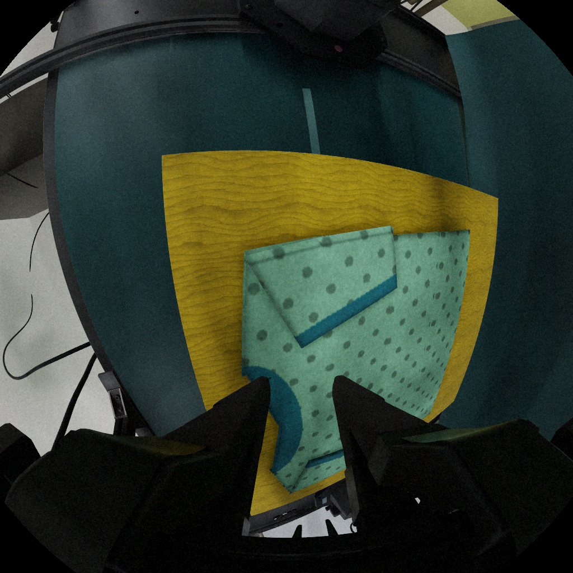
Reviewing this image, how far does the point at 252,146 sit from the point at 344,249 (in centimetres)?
14.9

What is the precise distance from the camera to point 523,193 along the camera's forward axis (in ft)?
1.008

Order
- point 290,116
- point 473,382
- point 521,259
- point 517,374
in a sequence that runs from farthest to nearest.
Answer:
point 473,382, point 517,374, point 521,259, point 290,116

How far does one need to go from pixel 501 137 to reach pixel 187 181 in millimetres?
588

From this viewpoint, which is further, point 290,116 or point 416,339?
point 416,339

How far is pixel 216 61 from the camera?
0.177m

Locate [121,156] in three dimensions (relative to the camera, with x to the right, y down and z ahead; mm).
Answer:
(-158, -124, 174)

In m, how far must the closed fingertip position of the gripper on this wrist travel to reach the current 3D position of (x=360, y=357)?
0.143

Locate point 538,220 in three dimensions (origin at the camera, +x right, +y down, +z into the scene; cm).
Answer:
(51.2, -13.4, 29.4)

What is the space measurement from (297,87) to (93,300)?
1.072 feet

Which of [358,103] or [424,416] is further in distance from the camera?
[424,416]

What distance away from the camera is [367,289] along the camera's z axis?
19.9 centimetres

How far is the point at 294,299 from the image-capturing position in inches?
6.76

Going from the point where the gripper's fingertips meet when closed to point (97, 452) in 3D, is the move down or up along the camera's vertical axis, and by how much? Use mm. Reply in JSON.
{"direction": "up", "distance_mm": 23}

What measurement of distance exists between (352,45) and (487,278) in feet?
1.414

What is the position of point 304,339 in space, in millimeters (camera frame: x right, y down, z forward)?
(14, 41, 185)

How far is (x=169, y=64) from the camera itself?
0.158 meters

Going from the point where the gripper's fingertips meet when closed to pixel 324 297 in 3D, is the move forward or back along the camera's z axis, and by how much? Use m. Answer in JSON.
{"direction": "forward", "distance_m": 0.082}

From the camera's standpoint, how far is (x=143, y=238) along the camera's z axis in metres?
0.207

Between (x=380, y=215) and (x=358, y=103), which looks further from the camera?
(x=358, y=103)

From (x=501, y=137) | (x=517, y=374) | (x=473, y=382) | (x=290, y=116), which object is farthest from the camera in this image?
(x=473, y=382)

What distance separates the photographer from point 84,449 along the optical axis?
0.075 ft

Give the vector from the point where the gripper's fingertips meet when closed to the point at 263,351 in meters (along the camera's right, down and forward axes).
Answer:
(-0.024, 0.001, 0.078)

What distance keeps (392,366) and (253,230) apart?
0.219 meters

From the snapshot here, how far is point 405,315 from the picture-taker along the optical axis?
238 millimetres

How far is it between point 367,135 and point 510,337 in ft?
1.892

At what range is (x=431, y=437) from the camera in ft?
0.132
